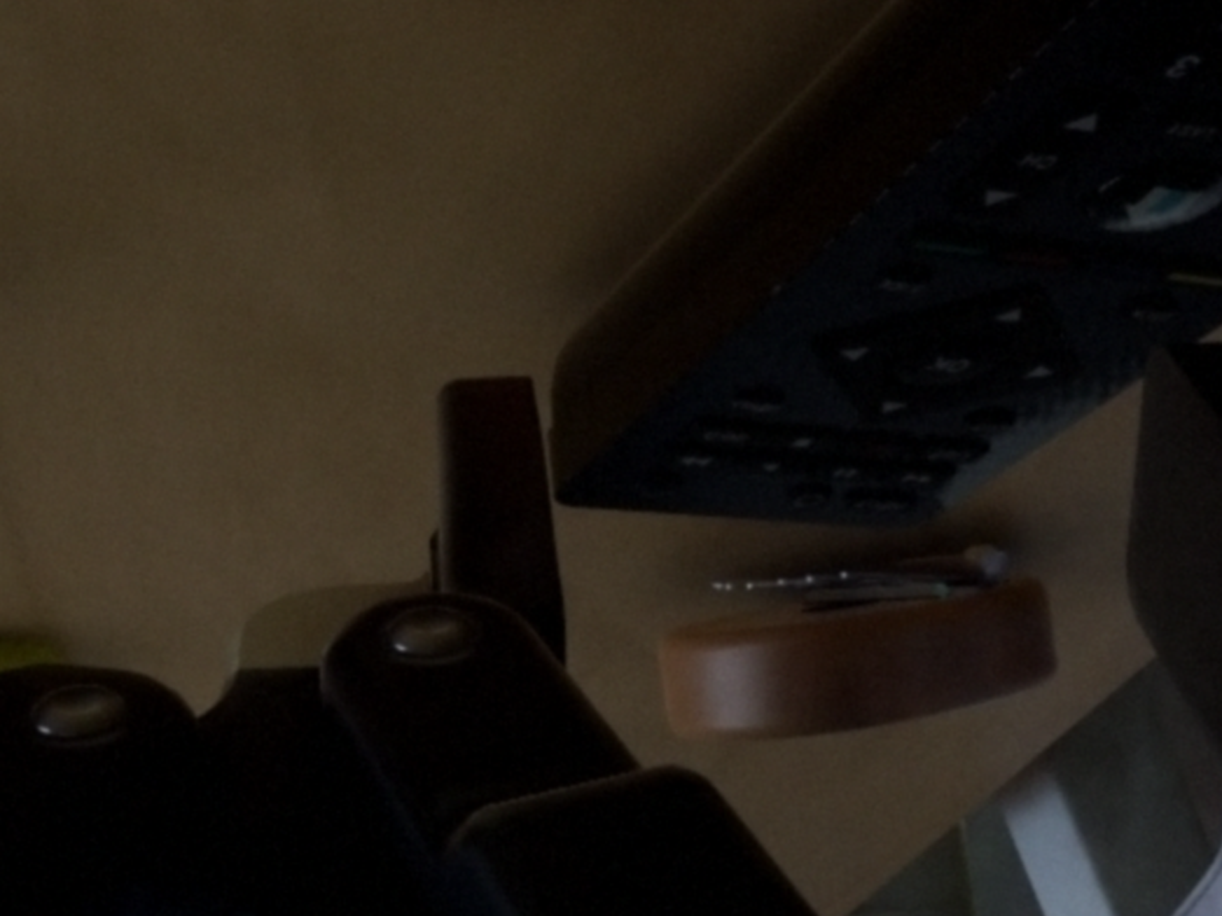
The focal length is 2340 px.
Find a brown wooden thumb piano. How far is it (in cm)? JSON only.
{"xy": [858, 650], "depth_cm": 36.1}
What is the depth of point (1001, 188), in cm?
21.9
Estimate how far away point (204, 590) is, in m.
0.382
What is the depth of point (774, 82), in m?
0.251
